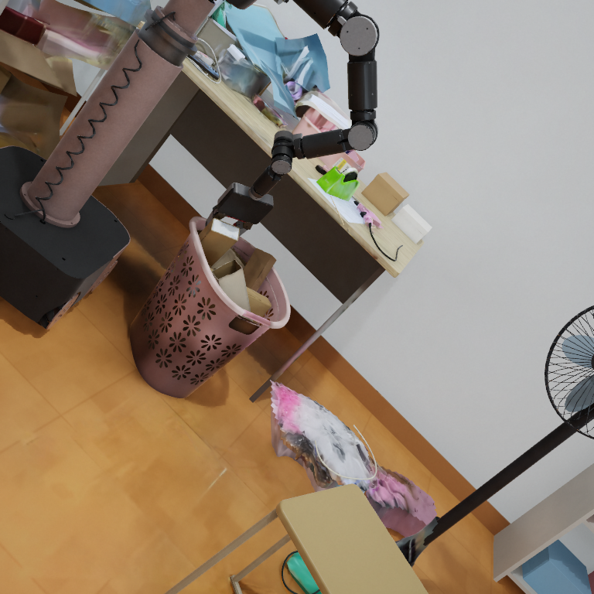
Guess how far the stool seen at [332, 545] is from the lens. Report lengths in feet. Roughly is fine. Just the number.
5
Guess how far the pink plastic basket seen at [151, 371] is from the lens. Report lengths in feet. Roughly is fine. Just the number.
7
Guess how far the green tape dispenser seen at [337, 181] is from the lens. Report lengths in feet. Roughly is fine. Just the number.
7
